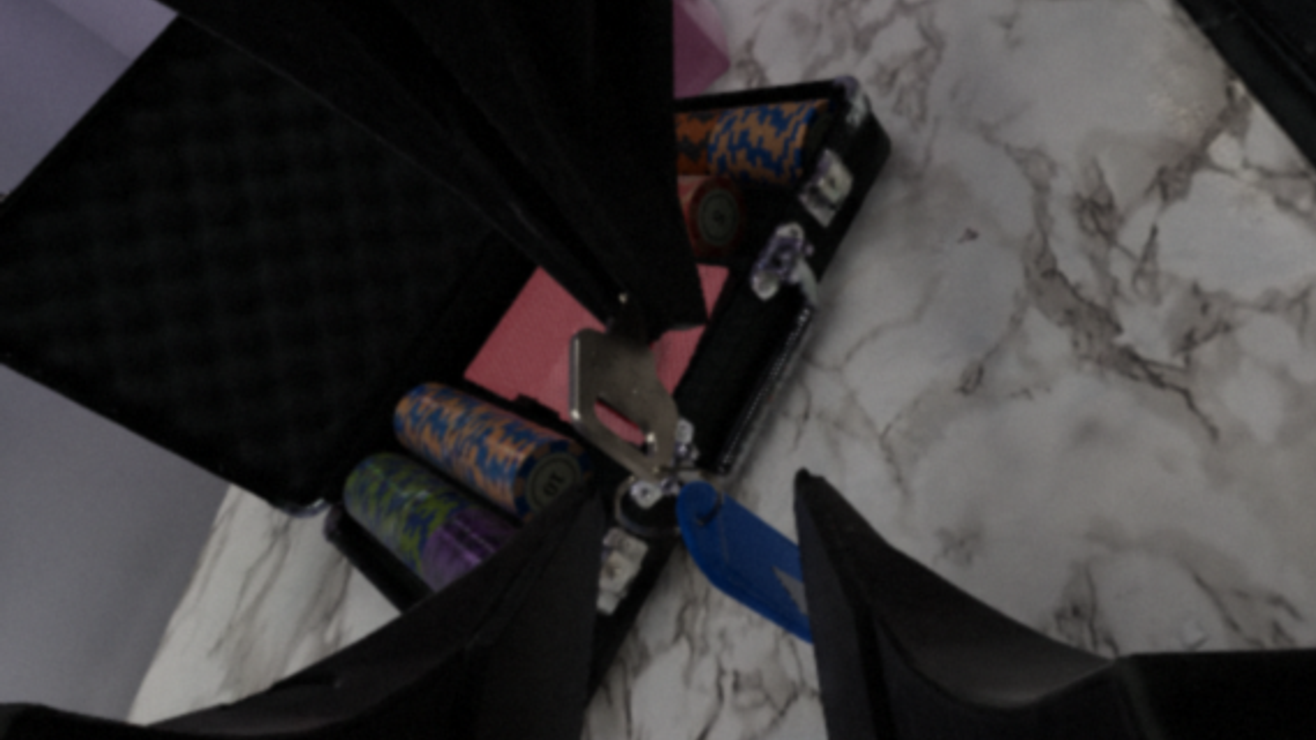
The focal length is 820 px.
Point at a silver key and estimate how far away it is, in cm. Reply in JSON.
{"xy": [627, 375], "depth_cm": 13.7}
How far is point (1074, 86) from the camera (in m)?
0.34
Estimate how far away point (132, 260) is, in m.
0.42
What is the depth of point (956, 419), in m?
0.29
